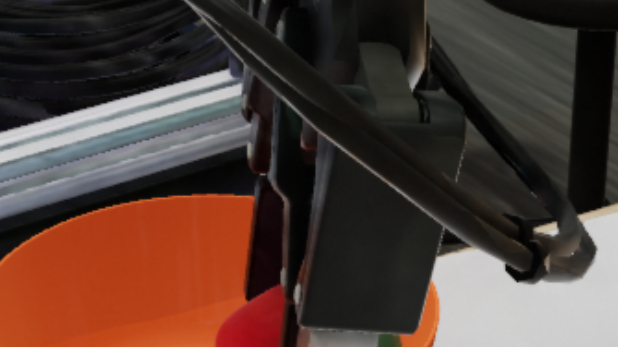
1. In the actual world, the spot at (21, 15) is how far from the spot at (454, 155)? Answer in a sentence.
The actual distance between the spot at (21, 15) and the spot at (454, 155) is close to 435 mm.
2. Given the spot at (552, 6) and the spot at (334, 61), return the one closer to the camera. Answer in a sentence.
The nearer to the camera, of the spot at (552, 6) and the spot at (334, 61), is the spot at (334, 61).
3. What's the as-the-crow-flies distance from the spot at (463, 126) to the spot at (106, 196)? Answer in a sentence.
Taking depth into account, the spot at (463, 126) and the spot at (106, 196) are 387 mm apart.
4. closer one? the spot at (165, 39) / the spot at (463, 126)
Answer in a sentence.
Weighing the spot at (165, 39) against the spot at (463, 126) for camera distance, the nearer is the spot at (463, 126).
